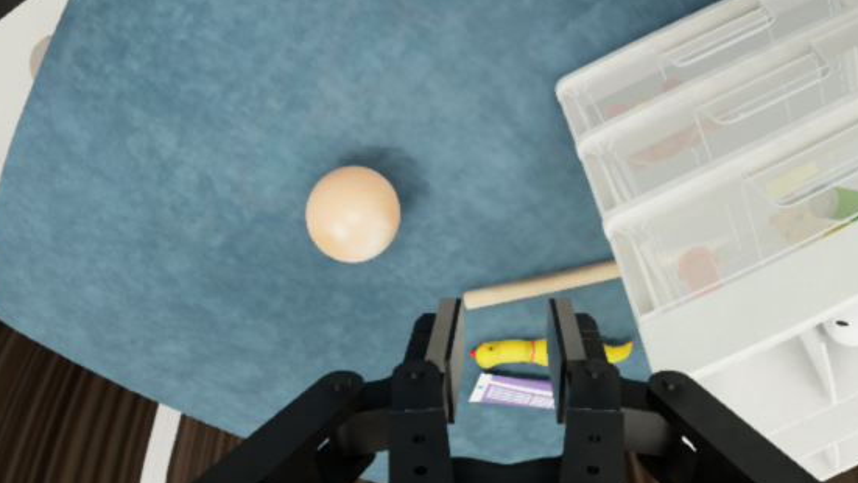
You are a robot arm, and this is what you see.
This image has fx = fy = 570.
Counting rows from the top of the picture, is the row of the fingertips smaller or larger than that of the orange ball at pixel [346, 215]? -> larger
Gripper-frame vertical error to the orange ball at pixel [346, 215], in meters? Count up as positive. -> -0.020
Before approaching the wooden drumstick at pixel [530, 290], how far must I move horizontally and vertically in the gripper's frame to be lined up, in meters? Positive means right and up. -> (0.021, -0.122)
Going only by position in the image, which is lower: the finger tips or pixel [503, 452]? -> pixel [503, 452]
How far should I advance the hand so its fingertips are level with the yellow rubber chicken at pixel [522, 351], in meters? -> 0.291
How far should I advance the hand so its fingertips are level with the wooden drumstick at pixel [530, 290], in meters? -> 0.263
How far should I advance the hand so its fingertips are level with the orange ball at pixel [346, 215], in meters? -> 0.161
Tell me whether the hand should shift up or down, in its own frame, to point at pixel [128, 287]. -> down
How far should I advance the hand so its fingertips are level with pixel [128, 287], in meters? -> 0.231
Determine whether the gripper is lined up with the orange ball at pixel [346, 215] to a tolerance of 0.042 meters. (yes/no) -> no
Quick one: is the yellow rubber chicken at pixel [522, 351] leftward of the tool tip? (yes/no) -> no
